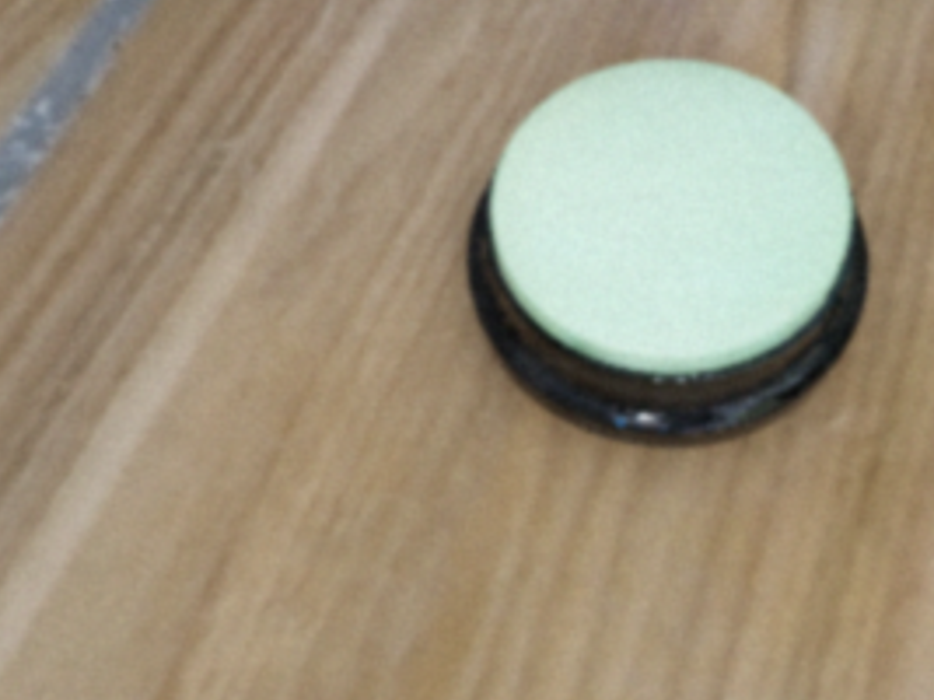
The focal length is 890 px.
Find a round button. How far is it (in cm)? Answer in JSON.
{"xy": [697, 257], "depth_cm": 17.3}
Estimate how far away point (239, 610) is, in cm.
19.3
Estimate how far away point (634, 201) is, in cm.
18.1
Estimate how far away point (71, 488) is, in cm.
21.3
